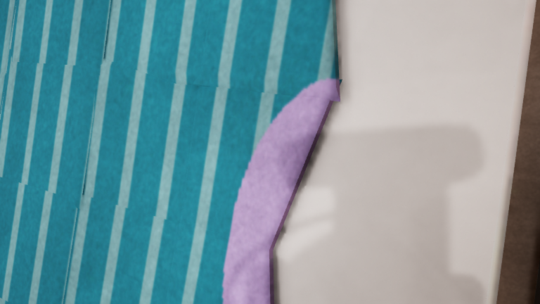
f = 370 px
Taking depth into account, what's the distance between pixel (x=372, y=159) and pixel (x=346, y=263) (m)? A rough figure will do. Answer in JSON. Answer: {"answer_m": 0.05}
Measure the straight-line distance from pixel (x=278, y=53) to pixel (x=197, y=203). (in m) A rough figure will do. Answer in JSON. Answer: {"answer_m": 0.09}
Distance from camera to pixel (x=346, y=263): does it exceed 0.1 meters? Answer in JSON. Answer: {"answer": true}
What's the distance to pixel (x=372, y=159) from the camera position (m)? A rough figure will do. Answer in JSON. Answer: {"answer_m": 0.17}
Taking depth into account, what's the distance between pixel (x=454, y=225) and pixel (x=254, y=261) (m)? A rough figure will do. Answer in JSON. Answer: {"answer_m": 0.09}
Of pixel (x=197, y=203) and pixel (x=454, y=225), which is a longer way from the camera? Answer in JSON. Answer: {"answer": "pixel (x=197, y=203)"}
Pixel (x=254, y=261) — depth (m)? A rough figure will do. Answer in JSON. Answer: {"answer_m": 0.18}
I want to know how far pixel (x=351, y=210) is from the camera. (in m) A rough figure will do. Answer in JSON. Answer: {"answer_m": 0.17}
